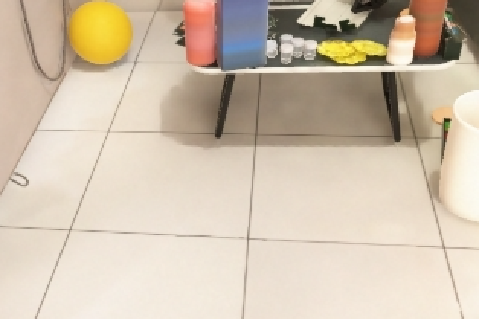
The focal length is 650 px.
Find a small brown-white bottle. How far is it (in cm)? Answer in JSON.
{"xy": [403, 31], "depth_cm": 138.4}
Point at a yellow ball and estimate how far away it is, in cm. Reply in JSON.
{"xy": [90, 40], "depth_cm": 196.5}
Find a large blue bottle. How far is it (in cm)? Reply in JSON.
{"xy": [250, 43], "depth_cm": 143.2}
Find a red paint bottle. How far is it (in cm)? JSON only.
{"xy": [205, 48], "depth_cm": 146.9}
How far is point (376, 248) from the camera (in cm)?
135.4
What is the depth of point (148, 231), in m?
1.451
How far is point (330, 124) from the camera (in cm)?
172.3
